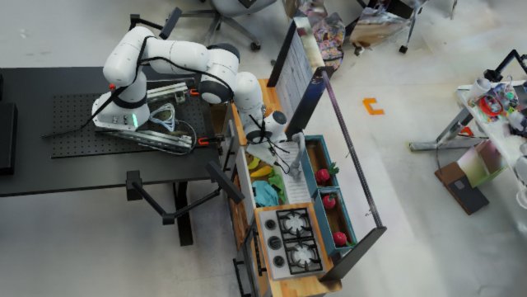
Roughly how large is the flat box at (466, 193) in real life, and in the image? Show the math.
Physical size: about 33.8 cm
Opposite edges: (444, 166), (479, 209)
Size in the image = sqrt((479 - 444)^2 + (209 - 166)^2) = 55 px
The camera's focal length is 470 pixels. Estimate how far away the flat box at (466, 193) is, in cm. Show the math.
Distance from the camera = focal length * physical size / size in the image = 470 * 33.8 / 55 = 288.8 cm
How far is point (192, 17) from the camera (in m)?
3.414
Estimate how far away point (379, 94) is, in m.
3.367
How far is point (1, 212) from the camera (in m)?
2.365
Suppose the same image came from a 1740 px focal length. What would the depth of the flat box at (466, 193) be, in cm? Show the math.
Distance from the camera = focal length * physical size / size in the image = 1740 * 33.8 / 55 = 1069.3 cm
